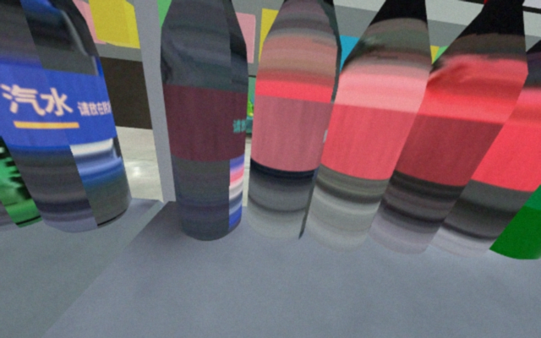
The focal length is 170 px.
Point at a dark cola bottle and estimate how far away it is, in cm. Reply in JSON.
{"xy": [210, 46], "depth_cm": 15.4}
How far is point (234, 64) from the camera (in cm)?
17.1
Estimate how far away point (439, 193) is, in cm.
21.1
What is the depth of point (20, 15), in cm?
14.8
